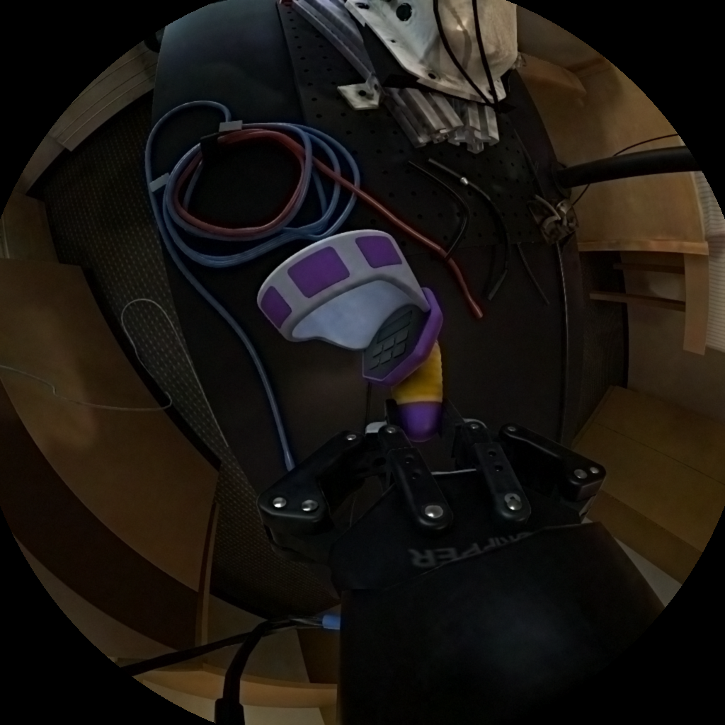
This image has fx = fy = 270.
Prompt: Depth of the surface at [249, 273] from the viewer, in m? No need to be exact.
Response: 0.21 meters

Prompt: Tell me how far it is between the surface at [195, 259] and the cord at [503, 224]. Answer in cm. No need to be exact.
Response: 32 centimeters

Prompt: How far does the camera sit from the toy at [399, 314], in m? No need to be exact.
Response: 0.17 meters

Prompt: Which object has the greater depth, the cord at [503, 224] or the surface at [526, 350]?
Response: the surface at [526, 350]

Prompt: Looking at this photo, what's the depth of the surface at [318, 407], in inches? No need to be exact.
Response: 10 inches

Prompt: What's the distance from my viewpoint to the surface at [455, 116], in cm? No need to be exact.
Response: 18 centimeters

